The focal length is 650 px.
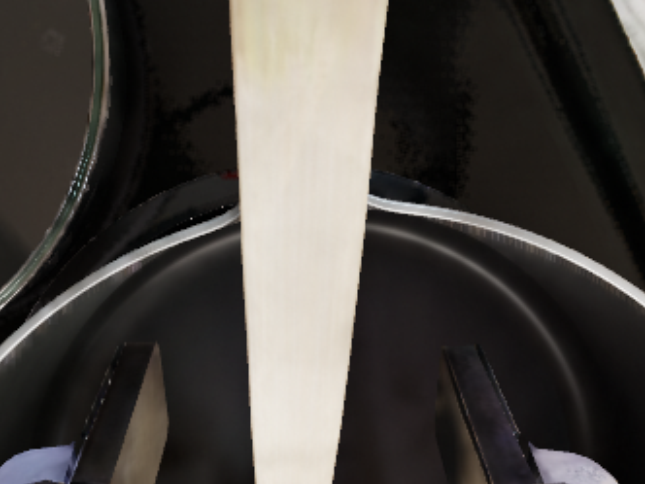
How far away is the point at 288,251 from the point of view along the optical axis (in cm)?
12.3

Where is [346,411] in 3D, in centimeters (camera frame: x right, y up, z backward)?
(0.7, -5.9, -22.3)

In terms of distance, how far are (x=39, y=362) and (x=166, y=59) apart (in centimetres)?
11.3

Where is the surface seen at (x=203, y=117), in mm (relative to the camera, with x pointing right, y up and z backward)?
(-43, 43, -231)

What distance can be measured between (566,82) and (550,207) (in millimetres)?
43

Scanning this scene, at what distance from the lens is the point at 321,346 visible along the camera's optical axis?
0.137 m

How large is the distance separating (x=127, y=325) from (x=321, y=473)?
9.2 centimetres

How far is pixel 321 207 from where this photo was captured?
119 millimetres

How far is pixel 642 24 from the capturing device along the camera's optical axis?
30.0 cm

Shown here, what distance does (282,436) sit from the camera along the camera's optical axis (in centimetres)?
15.0

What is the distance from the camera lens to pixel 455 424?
109mm

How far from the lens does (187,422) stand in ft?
0.721

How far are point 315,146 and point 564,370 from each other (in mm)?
152

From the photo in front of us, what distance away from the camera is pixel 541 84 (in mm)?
237
